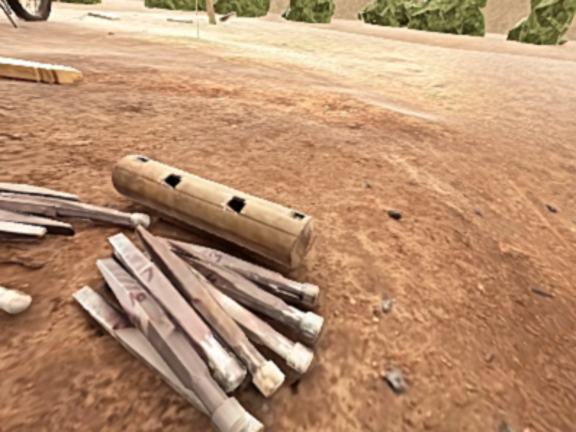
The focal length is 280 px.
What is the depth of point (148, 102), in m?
0.809
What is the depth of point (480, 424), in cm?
23.2
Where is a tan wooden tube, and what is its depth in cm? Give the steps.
Position in the image: (195, 206)
Opposite edges: (201, 228), (220, 184)
Apparent size = √((220 − 201)² + (228 − 184)²) = 48 px
Physical size ≈ 5.8 cm
Distance from the camera = focal length × physical size / apparent size = 280 × 5.8 / 48 = 33.8 cm
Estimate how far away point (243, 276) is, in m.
0.296
